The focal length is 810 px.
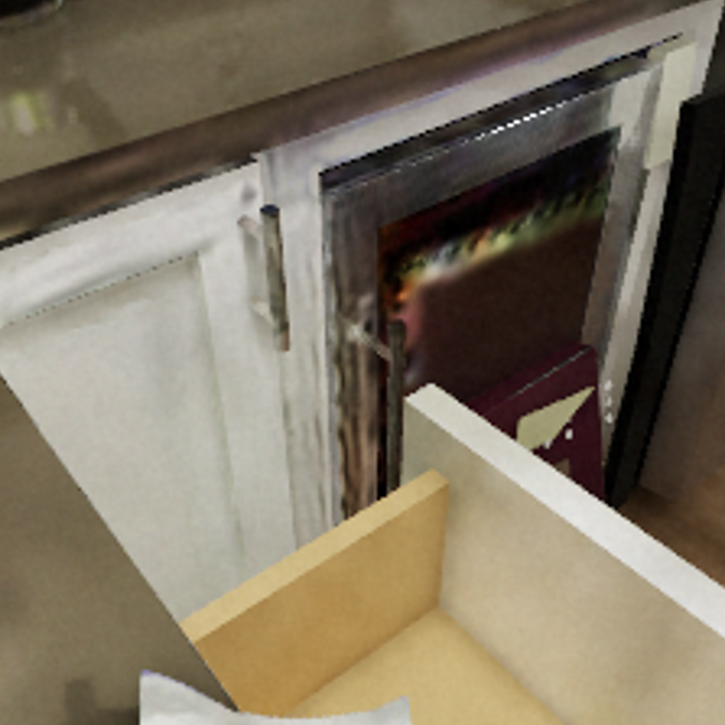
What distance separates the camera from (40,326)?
588 millimetres

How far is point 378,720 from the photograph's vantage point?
215mm

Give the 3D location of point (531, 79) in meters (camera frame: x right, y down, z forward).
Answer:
(0.164, -0.280, 0.824)

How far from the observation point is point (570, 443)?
44.83 inches

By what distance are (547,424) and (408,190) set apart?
438 mm

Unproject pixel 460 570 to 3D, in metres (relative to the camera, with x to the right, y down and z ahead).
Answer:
(0.048, 0.107, 0.416)

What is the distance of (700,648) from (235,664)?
185 millimetres

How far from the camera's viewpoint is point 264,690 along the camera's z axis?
1.225 feet

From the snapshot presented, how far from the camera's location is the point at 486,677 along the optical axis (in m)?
0.41

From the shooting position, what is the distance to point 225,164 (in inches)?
24.76

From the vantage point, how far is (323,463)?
0.91 metres

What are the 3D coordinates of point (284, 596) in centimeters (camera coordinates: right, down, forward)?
(-3.5, 10.1, 34.6)

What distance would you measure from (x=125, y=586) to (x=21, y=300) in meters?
0.36

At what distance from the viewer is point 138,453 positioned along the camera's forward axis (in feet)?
2.33

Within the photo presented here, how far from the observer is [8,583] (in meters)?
0.25
